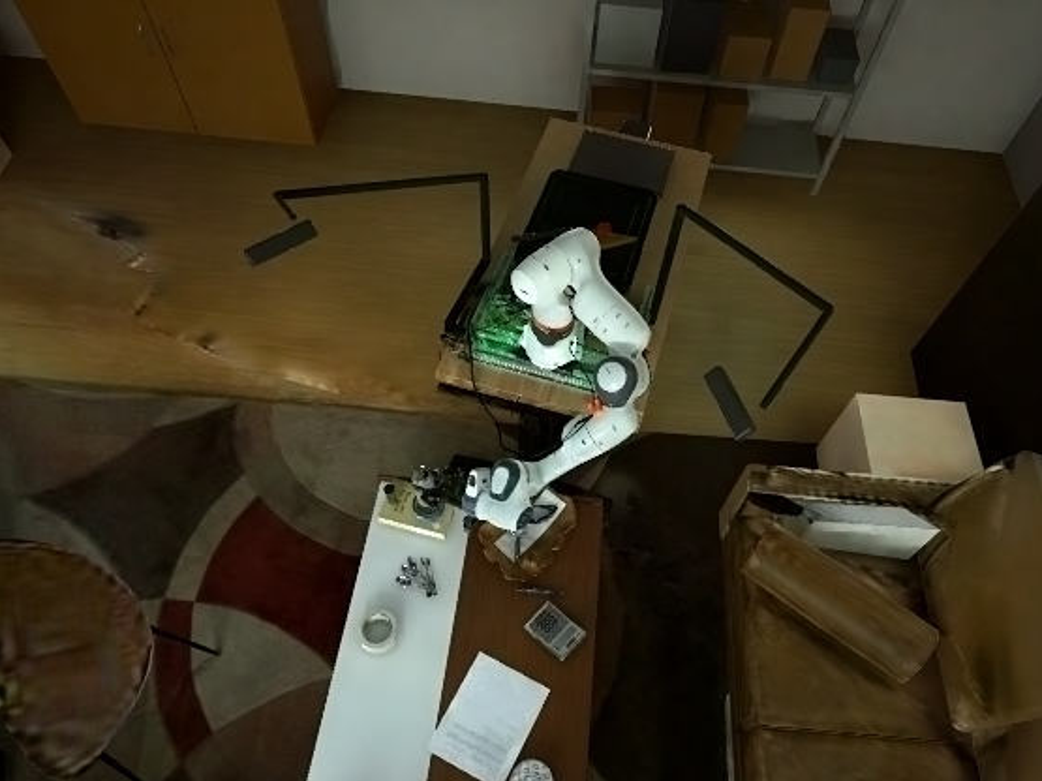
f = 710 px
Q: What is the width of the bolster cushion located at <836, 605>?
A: 0.17m
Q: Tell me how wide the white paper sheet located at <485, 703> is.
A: 0.22m
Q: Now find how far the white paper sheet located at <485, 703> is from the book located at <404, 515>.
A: 0.59m
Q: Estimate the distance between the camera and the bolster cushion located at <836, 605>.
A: 1.86m
